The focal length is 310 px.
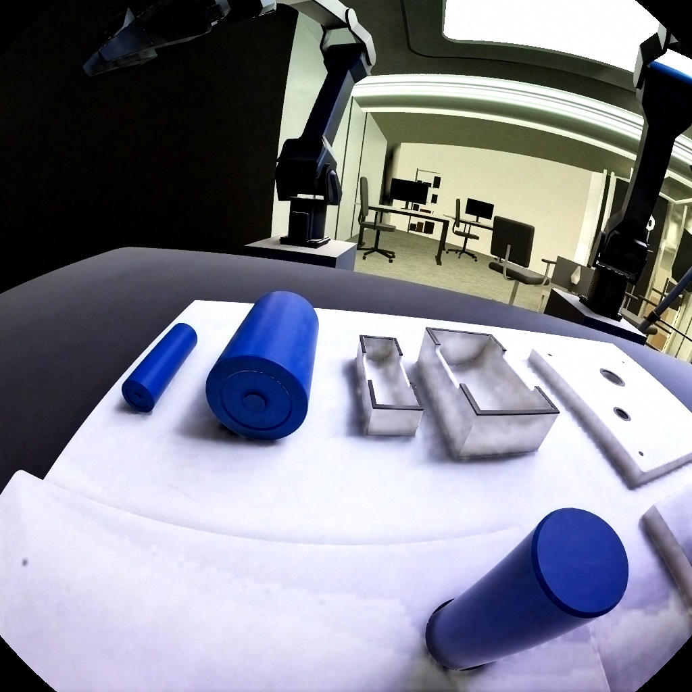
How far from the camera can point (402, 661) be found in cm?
3.4

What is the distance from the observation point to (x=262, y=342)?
9.0cm

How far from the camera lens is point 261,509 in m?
0.076

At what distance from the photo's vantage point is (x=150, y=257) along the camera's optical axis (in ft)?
1.078

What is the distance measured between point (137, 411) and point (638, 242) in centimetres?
54.2

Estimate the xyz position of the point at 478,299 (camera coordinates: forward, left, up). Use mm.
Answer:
(304, -139, 49)

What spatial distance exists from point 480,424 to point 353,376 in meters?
0.064

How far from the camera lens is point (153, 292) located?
0.731 ft

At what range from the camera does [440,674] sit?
0.103 ft

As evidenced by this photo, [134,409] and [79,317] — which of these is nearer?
[134,409]

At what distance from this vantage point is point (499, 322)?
0.822ft

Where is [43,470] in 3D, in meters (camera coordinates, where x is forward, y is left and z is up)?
(0.068, 0.110, -0.045)

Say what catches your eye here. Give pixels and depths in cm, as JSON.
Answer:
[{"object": "blue peg", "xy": [513, 611], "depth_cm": 2.3}, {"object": "light stand", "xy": [676, 292], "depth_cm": 42.9}, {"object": "large blue cylinder", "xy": [274, 341], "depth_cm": 9.3}]

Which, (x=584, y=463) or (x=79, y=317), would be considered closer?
(x=584, y=463)

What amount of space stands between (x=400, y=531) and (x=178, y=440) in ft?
0.252

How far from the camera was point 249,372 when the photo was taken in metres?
0.087

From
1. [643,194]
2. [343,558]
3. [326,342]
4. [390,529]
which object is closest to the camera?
[343,558]

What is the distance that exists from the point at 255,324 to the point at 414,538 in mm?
83
